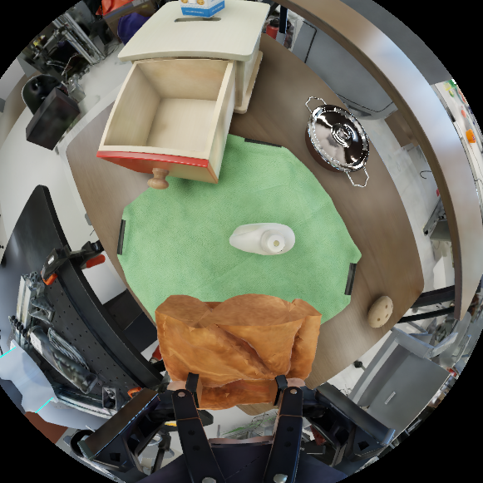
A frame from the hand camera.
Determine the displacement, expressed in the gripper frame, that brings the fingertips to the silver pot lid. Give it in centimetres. 13.7 centimeters to the right, 24.5 centimeters up and 7.4 centimeters forward
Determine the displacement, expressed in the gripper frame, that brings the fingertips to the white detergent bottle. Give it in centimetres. 3.1 centimeters to the right, 9.7 centimeters up and 1.1 centimeters forward
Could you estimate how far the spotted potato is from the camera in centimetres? roughly 20.3 centimeters
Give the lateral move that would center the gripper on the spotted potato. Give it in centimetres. 23.2 centimeters to the right
